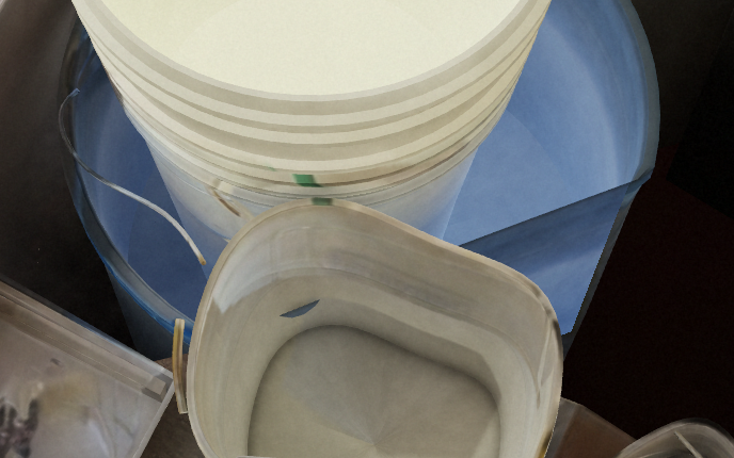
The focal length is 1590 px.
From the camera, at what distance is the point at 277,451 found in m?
1.110

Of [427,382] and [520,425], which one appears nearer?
[520,425]

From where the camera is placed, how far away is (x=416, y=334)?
3.667 ft

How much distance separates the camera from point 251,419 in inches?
44.07

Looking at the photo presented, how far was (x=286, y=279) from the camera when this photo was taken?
1.082m

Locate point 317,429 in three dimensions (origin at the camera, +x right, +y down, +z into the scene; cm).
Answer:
(-3.5, 14.2, 111.7)

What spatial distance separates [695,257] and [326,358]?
0.962 metres

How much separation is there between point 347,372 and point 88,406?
0.608 feet

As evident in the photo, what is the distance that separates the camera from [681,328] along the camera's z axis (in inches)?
76.84

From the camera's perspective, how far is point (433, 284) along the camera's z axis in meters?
1.048

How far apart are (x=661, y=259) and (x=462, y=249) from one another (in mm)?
1035

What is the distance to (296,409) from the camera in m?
1.123

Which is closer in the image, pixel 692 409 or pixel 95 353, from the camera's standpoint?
pixel 95 353

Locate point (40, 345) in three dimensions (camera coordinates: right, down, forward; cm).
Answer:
(-23.6, 8.4, 114.1)

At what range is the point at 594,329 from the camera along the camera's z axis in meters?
1.950

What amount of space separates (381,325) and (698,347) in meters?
0.905

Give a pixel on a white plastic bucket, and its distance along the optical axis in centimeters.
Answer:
(440, 381), 113.3 centimeters

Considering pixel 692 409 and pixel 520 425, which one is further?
pixel 692 409
